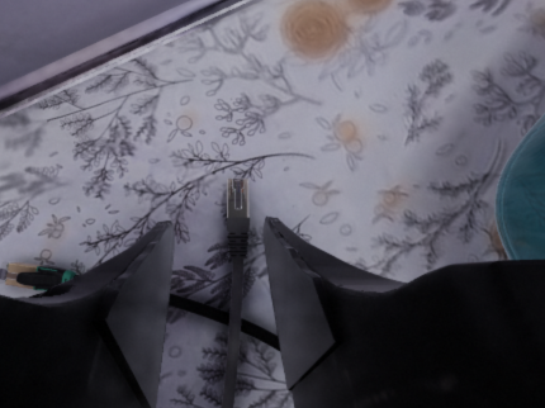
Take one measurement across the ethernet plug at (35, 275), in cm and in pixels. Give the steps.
Actual size ~ 1.3 cm
Edge pixels: (34, 289), (37, 264)
Size in pixels = sqrt((37 - 34)**2 + (289 - 264)**2) = 25 px
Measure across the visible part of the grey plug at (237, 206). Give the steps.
Actual size ~ 4.3 cm
Edge pixels: (237, 178), (237, 258)
Size in pixels = 258 - 178 = 80 px
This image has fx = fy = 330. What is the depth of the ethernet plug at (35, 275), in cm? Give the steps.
Depth = focal length * actual size / size in pixels = 330 * 1.3 / 25 = 17.2 cm
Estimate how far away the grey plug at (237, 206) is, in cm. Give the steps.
Depth = focal length * actual size / size in pixels = 330 * 4.3 / 80 = 17.7 cm
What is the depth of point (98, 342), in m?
0.07
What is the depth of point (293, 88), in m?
0.19
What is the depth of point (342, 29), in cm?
19.6
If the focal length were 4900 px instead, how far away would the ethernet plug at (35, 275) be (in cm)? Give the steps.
Depth = focal length * actual size / size in pixels = 4900 * 1.3 / 25 = 254.8 cm
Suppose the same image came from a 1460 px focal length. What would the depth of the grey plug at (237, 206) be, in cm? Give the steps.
Depth = focal length * actual size / size in pixels = 1460 * 4.3 / 80 = 78.5 cm
